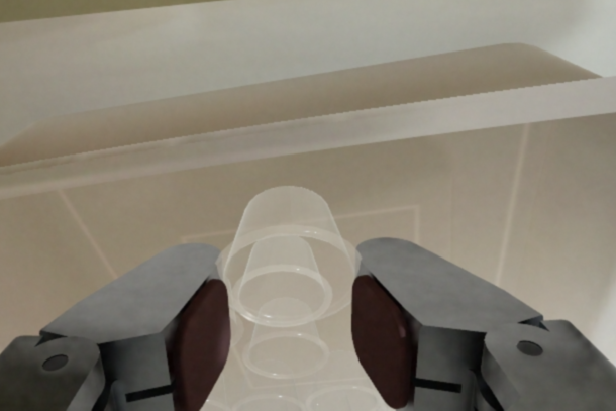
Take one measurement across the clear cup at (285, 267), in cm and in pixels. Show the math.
True size ≈ 4.4 cm
Edge pixels: (246, 207), (320, 319)
Size in the image = √((320 − 246)² + (319 − 207)²) = 134 px
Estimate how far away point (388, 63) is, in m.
0.173
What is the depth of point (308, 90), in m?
0.161
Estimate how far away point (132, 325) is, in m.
0.115
